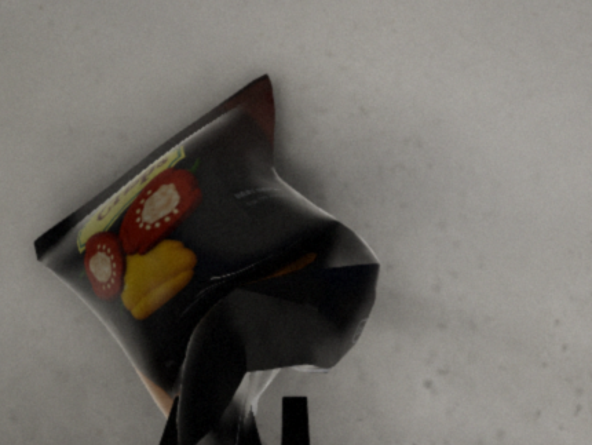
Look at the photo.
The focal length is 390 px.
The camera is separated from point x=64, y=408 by 18.4 cm.
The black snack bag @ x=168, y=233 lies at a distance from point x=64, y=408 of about 12.2 cm.
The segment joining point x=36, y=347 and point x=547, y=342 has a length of 23.0 cm.
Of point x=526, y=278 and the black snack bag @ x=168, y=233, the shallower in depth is the black snack bag @ x=168, y=233.
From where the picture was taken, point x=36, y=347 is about 18.5 cm away.
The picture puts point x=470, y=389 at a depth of 18.0 cm.
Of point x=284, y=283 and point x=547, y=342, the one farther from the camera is point x=547, y=342.
